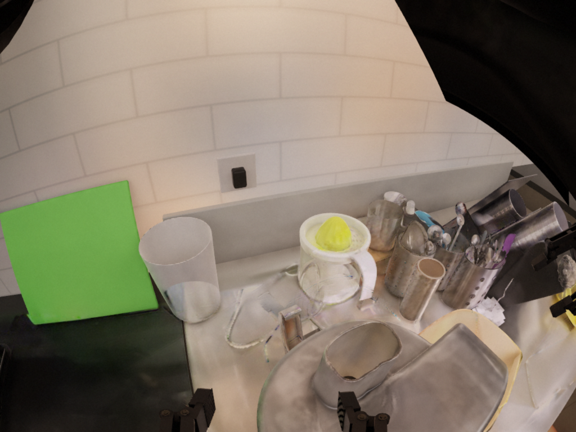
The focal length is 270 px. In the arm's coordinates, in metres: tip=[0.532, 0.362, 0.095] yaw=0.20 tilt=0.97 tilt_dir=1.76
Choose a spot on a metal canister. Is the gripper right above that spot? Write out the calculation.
Metal canister: pixel (422, 286)
Going straight down, the gripper lands at: (278, 427)
Gap right in the image: about 0.277 m
Gap up in the image: about 0.274 m
Image right, in the arm's axes = (cos(yaw), sin(yaw)) = (cos(0.20), sin(0.20)) = (0.980, 0.199)
Image up, in the arm's axes = (-sin(yaw), cos(yaw)) = (-0.199, 0.980)
Move = gap right * image right + gap up * image up = 0.277 * (0.980, 0.199) + 0.274 * (-0.199, 0.980) = (0.217, 0.324) m
Target = tip + move = (0.532, 0.362) + (0.217, 0.324) = (0.749, 0.686) m
Distance to move = sqrt(0.217^2 + 0.324^2) = 0.390 m
Lined up (within 0.02 m)? 0.390 >= 0.02, so no
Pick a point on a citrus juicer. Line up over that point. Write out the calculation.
Citrus juicer: pixel (337, 236)
Going straight down, the gripper lands at: (278, 427)
Gap right in the image: about 0.110 m
Gap up in the image: about 0.383 m
Image right, in the arm's axes = (cos(yaw), sin(yaw)) = (cos(0.20), sin(0.20)) = (0.980, 0.199)
Image up, in the arm's axes = (-sin(yaw), cos(yaw)) = (-0.199, 0.980)
Move = gap right * image right + gap up * image up = 0.110 * (0.980, 0.199) + 0.383 * (-0.199, 0.980) = (0.032, 0.397) m
Target = tip + move = (0.532, 0.362) + (0.032, 0.397) = (0.564, 0.759) m
Distance to move = sqrt(0.032^2 + 0.397^2) = 0.398 m
Lined up before moving (within 0.02 m)? 0.398 >= 0.02, so no
